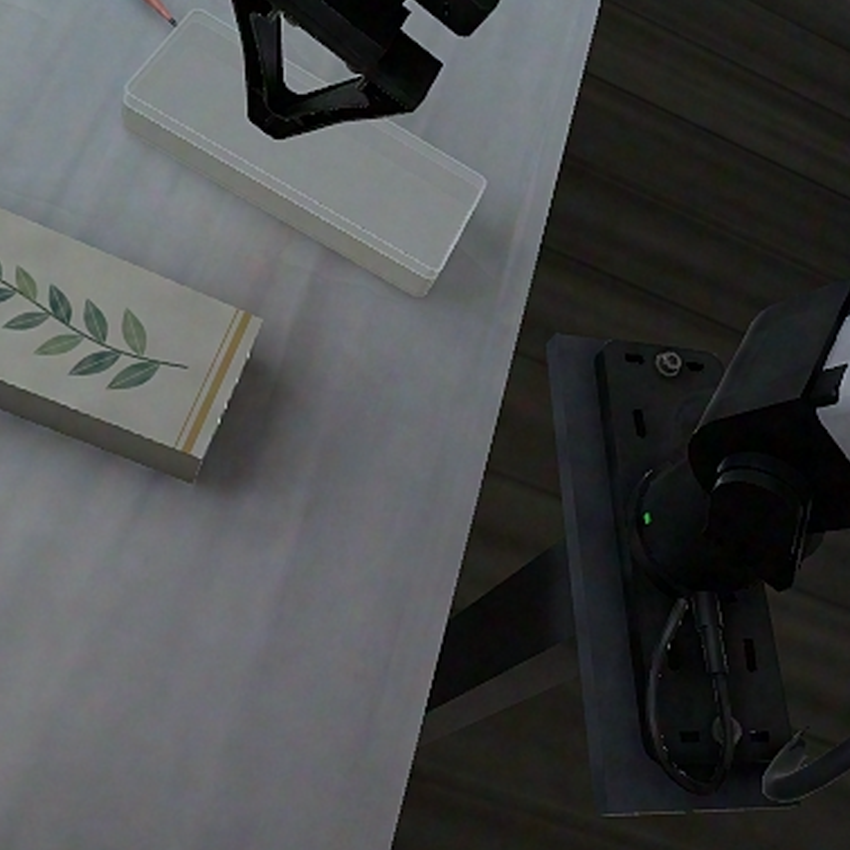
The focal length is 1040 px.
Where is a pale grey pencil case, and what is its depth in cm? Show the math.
Location: (333, 190)
Edge pixels: (146, 60), (458, 239)
Span in pixels = √((458 − 146)² + (239 − 60)²) = 360 px
Real span ≈ 16.6 cm
Distance from the camera = focal length × real span / span in pixels = 1040 × 16.6 / 360 = 48.0 cm
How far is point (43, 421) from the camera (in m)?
0.416
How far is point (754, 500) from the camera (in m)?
0.367
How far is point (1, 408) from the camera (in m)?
0.416
